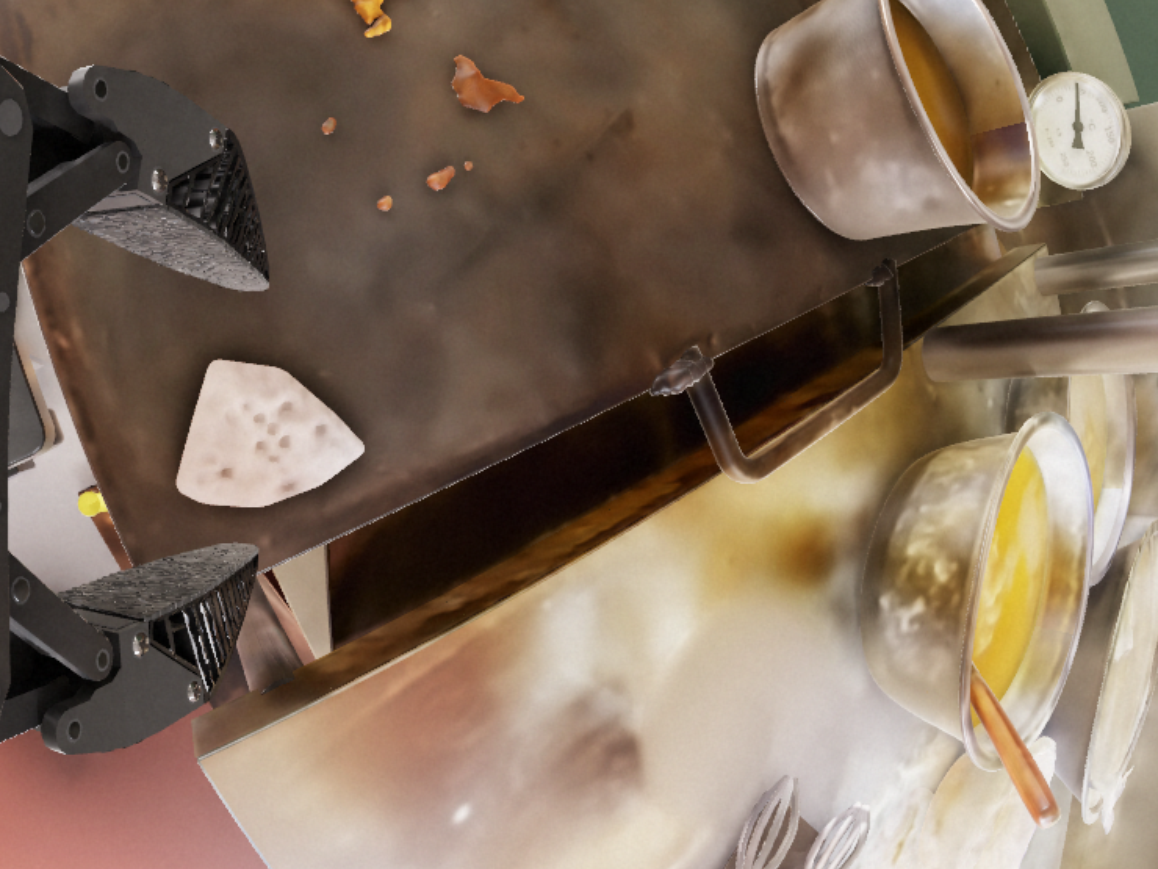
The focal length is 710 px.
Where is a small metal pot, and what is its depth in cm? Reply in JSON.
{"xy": [908, 39], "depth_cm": 30.8}
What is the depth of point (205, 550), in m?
0.177
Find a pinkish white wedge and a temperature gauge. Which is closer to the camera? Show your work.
Pinkish white wedge: at (241, 461), depth ≈ 21.1 cm
Temperature gauge: at (1071, 122), depth ≈ 38.0 cm
Depths: 21.1 < 38.0
Closer to the camera: pinkish white wedge
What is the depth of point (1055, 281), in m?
0.514
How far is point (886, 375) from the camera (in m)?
0.374
